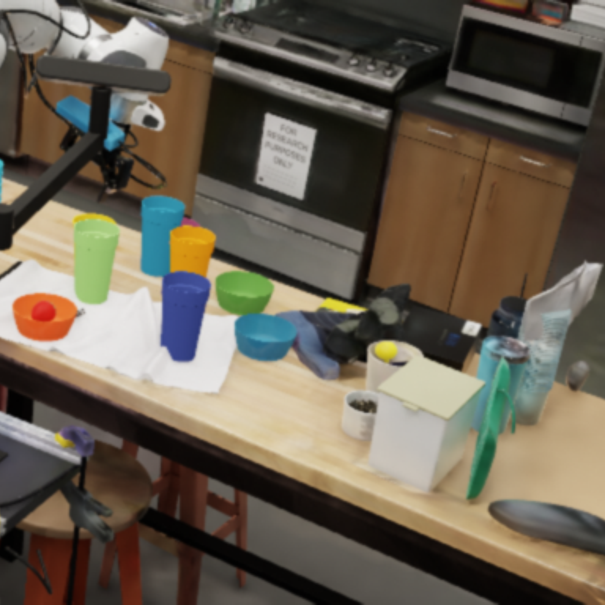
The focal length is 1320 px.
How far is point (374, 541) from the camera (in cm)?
217.5
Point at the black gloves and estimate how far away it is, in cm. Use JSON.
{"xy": [369, 331], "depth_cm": 246.5}
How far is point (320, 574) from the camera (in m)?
3.59
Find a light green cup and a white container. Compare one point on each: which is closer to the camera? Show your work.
Light green cup: at (89, 241), depth ≈ 252.5 cm
White container: at (419, 441), depth ≈ 212.0 cm
Compare the depths: 212.0 < 252.5
Closer: white container
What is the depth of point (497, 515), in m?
2.08
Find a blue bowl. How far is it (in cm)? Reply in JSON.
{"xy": [252, 333], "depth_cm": 255.2}
